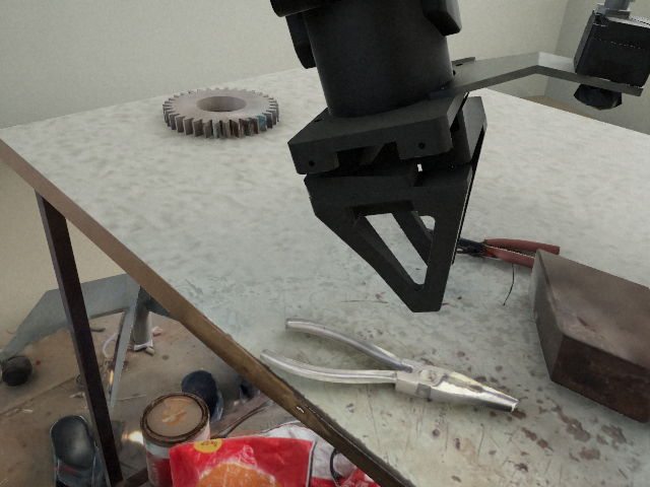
Going by depth from the camera, is point (19, 315) the nearer one relative to the steel pliers at (430, 383)? True or false? -> False
The toothed metal ring at (262, 114) is it farther from camera than point (7, 348)? True or false? -> False
Guess how far point (11, 345) is from the lens. Use centimeters. Tell me briefly. -> From the lens, point (11, 345) is about 144.3 cm away.
